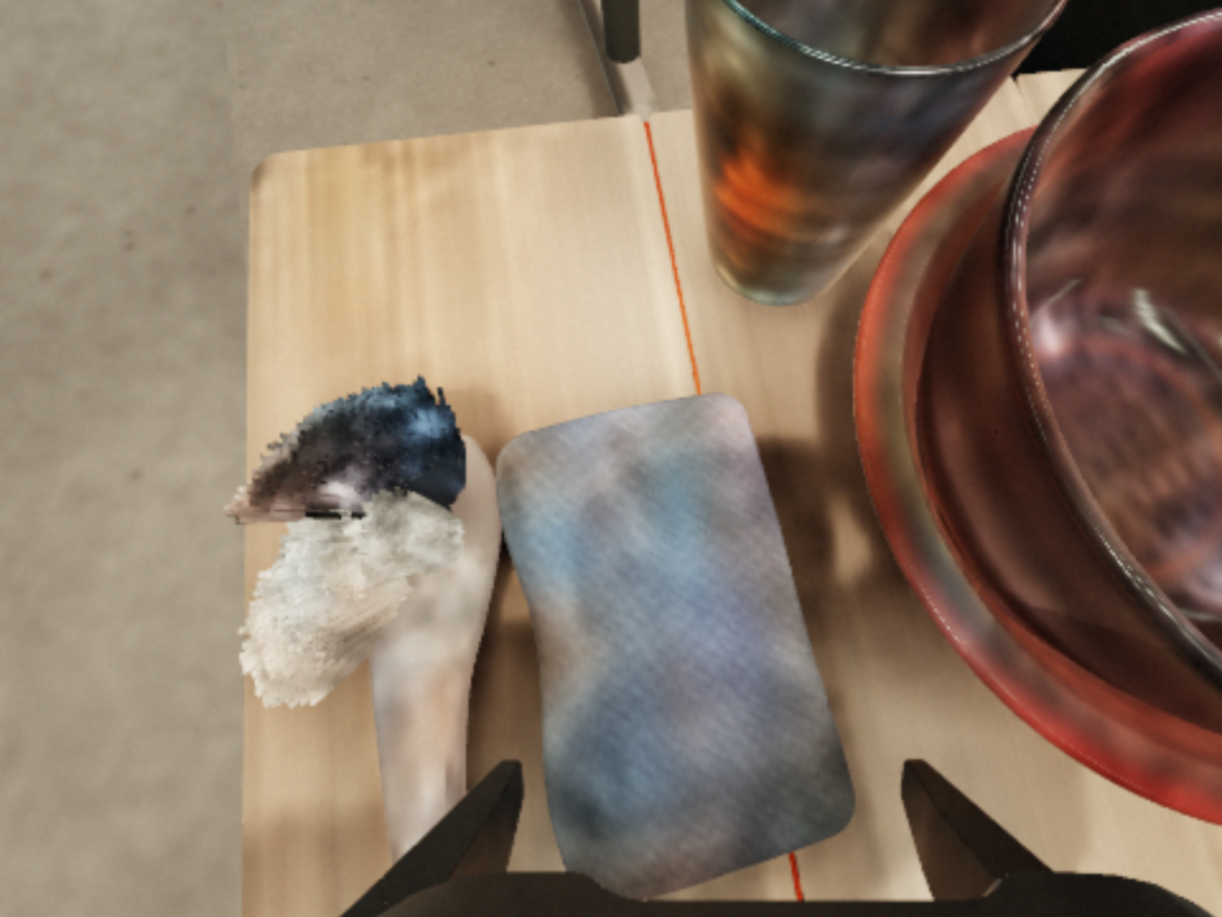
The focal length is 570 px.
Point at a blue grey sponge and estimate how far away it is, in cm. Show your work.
Position in the image: (650, 625)
Endpoints: (592, 415), (722, 875)
Size in the image = sqrt((722 - 592)**2 + (875 - 415)**2) = 478 px
Actual size ~ 11.3 cm
Depth = focal length * actual size / size in the image = 570 * 11.3 / 478 = 13.5 cm
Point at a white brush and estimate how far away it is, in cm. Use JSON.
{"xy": [390, 475], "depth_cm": 13.3}
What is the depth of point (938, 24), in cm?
14.0
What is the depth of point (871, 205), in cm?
13.4
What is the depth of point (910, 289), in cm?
12.6
